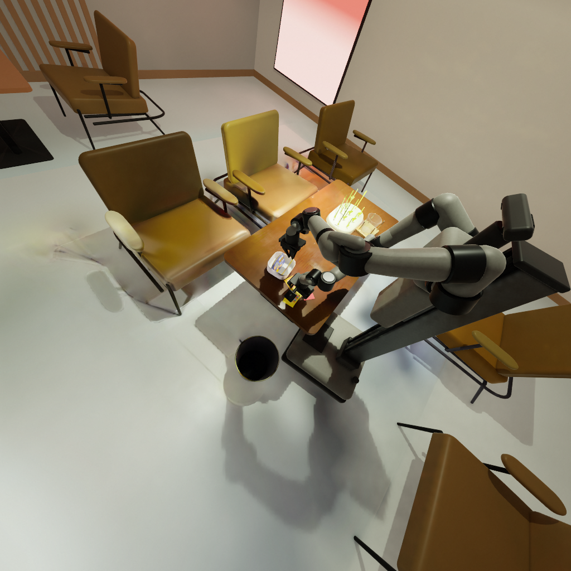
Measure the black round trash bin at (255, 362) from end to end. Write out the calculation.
Real size ~ 25.0 cm
Edge pixels: (257, 335), (257, 381)
Apparent size = 381 - 335 = 46 px
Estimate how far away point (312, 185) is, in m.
1.892
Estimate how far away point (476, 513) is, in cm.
94.7
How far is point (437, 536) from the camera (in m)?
0.867
